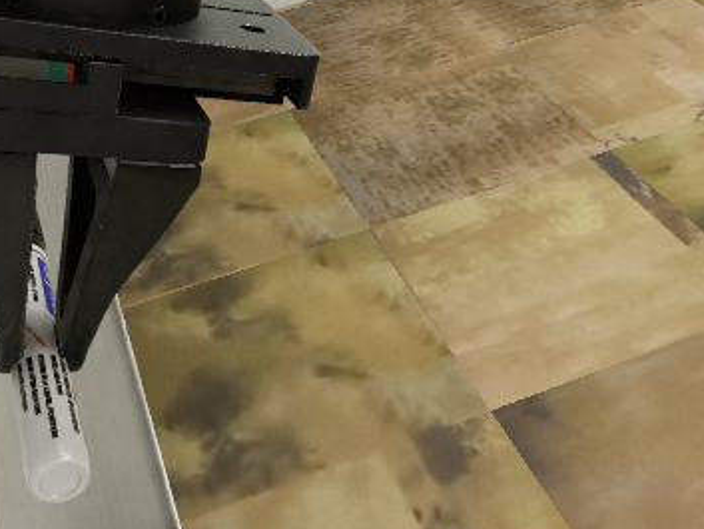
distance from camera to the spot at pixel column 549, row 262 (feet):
5.5
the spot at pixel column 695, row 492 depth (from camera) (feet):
4.2
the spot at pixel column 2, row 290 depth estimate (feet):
0.8
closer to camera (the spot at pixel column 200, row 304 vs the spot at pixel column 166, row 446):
spot at pixel column 166, row 446
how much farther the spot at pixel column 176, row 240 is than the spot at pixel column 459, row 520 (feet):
1.9
